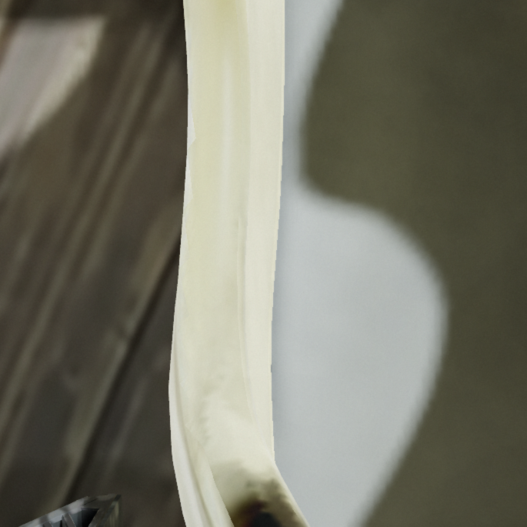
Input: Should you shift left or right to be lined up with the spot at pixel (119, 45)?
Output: left
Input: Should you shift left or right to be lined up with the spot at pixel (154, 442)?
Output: left
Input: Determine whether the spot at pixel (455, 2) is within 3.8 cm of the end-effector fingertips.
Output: no
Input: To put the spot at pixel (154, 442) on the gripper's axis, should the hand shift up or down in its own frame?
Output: down
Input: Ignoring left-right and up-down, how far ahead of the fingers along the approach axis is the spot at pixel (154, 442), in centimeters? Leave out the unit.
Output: 4.5
